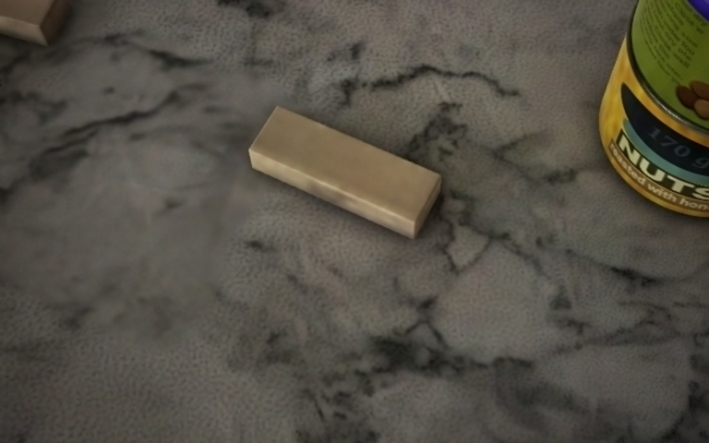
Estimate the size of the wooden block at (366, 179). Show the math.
Actual size ≈ 7.7 cm
Opposite edges: (259, 132), (430, 208)
Size in the image = √((430 − 259)² + (208 − 132)²) = 187 px
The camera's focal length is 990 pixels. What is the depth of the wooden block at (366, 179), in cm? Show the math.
Distance from the camera = focal length × actual size / size in the image = 990 × 7.7 / 187 = 40.8 cm
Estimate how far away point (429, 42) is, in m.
0.44
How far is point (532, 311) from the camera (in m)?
0.38
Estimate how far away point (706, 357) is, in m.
0.37
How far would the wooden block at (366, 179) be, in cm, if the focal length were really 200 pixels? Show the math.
Distance from the camera = focal length × actual size / size in the image = 200 × 7.7 / 187 = 8.2 cm
